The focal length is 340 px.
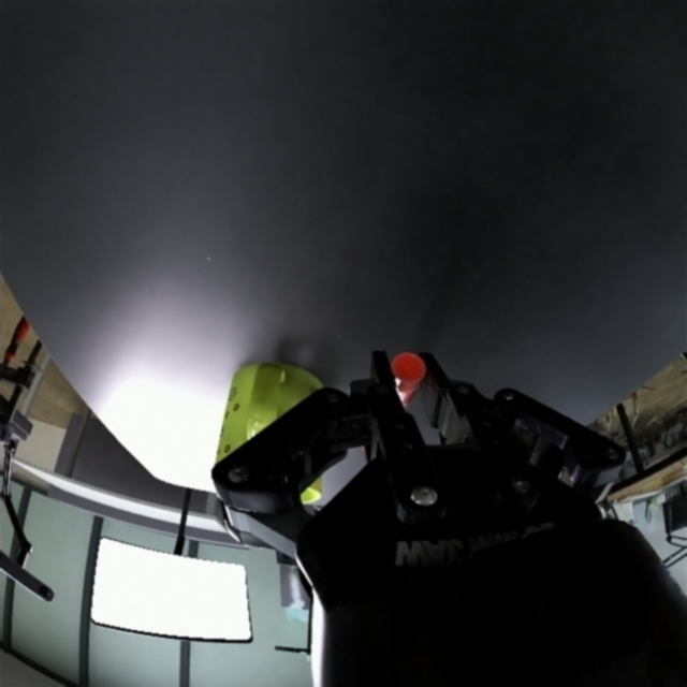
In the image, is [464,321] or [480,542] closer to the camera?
[480,542]

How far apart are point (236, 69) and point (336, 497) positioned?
158 millimetres

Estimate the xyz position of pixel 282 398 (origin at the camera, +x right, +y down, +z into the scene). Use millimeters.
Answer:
(-45, 41, 244)

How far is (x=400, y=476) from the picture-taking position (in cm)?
7.6

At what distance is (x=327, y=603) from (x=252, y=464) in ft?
0.143

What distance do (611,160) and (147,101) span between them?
229 mm

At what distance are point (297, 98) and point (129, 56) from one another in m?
0.082

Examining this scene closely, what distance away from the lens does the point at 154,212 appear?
0.504ft

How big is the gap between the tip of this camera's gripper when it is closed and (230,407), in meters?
0.146

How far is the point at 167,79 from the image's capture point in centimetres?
9.9

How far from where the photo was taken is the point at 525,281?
19.1 cm

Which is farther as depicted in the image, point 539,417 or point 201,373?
point 201,373

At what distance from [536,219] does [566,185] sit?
2.7 centimetres

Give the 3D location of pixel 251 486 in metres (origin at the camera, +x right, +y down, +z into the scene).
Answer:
(-0.023, 0.035, 0.076)

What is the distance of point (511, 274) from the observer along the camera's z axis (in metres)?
0.187

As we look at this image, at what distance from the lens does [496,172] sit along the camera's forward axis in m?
0.136

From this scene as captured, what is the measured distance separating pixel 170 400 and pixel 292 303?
0.213m

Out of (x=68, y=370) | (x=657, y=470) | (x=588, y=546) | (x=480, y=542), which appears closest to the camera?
(x=588, y=546)

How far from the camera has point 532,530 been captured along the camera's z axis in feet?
0.207

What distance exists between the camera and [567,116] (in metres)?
0.106

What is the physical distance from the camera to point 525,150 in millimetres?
125

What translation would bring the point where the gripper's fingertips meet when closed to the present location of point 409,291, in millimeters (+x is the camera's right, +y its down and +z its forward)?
(11, -45, 31)

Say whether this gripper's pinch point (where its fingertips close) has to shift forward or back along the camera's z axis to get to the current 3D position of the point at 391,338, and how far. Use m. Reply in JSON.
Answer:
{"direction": "forward", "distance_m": 0.068}

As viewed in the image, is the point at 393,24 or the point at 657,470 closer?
the point at 393,24

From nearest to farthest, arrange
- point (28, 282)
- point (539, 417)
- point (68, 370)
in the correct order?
point (539, 417) → point (28, 282) → point (68, 370)

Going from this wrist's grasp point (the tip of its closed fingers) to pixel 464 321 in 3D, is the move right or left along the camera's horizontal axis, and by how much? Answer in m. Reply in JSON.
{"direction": "right", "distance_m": 0.054}

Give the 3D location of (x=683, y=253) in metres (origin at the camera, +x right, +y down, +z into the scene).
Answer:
(0.253, -0.067, 0.152)
